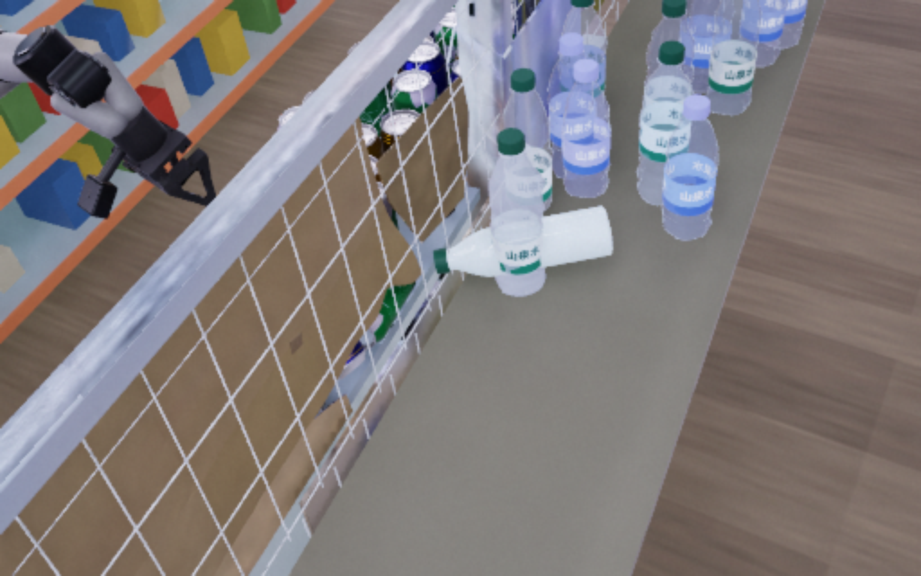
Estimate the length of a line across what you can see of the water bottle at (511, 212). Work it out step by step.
Physical size ≈ 6.0 cm
Edge pixels: (491, 212), (542, 212)
Size in pixels = 542 - 491 = 51 px
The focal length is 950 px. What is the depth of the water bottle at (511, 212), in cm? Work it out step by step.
Distance from the camera = focal length * physical size / size in pixels = 950 * 6.0 / 51 = 111.8 cm
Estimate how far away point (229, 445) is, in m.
0.893
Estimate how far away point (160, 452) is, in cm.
80.5
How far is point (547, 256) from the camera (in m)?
1.152
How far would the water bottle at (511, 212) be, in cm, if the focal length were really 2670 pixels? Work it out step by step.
Distance from the camera = focal length * physical size / size in pixels = 2670 * 6.0 / 51 = 314.1 cm
